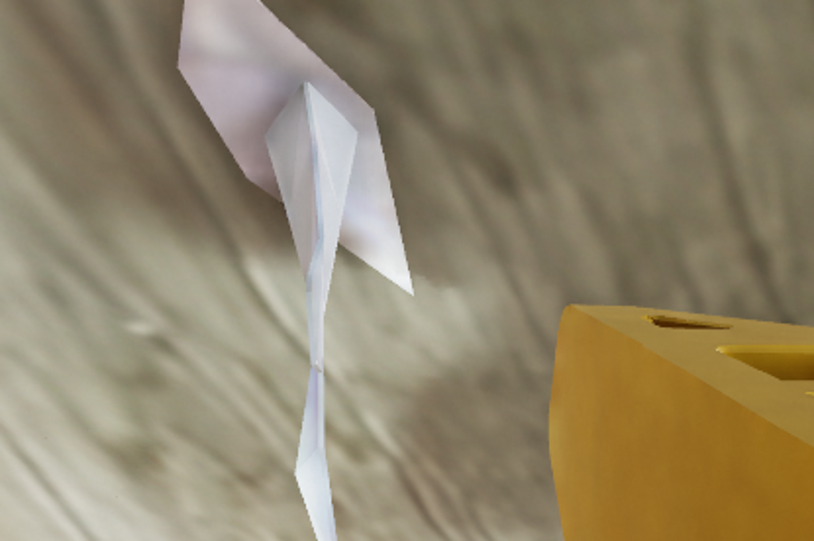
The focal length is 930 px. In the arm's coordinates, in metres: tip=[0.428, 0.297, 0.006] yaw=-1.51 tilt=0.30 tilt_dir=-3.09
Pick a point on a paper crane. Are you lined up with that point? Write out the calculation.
Paper crane: pixel (265, 67)
Where the gripper would land: (291, 63)
Offset right in the image ~ -0.003 m
Offset up in the image ~ -0.001 m
Image right, in the arm's axes = (cos(yaw), sin(yaw)) = (cos(-1.51), sin(-1.51)) = (0.061, -0.998)
Image up, in the arm's axes = (-sin(yaw), cos(yaw)) = (0.998, 0.061)
Move = offset right * image right + offset up * image up = -0.003 * (0.061, -0.998) + (-0.001) * (0.998, 0.061) = (-0.001, 0.003) m
Target = tip + move = (0.428, 0.297) + (-0.001, 0.003) = (0.427, 0.300) m
Distance to move = sqrt((-0.001)**2 + 0.003**2) = 0.003 m
Lined up (within 0.02 m)? 0.003 < 0.02, so yes
